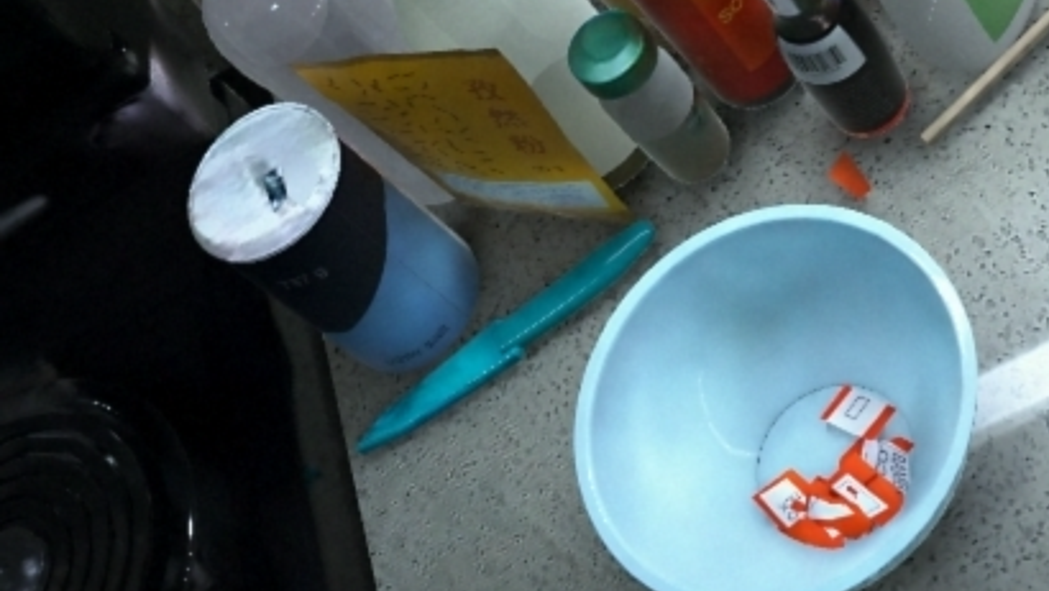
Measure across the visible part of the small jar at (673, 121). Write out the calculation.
Actual span ≈ 4.0 cm
Edges: (642, 150), (703, 95)
Span in pixels = sqrt((703 - 642)^2 + (150 - 95)^2) = 82 px
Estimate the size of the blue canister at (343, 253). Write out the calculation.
Actual span ≈ 16.2 cm
Edges: (215, 140), (449, 346)
Span in pixels = sqrt((449 - 215)^2 + (346 - 140)^2) = 312 px
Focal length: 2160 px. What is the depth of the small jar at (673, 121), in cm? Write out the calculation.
Distance = focal length * actual span / span in pixels = 2160 * 4.0 / 82 = 105.4 cm
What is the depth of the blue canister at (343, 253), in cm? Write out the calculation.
Distance = focal length * actual span / span in pixels = 2160 * 16.2 / 312 = 112.2 cm
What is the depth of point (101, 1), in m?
1.120
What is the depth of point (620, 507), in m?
0.949
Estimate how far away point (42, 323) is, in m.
1.174
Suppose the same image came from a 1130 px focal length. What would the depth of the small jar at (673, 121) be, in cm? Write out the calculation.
Distance = focal length * actual span / span in pixels = 1130 * 4.0 / 82 = 55.1 cm
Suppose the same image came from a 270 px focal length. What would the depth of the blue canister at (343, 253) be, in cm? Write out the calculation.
Distance = focal length * actual span / span in pixels = 270 * 16.2 / 312 = 14.0 cm
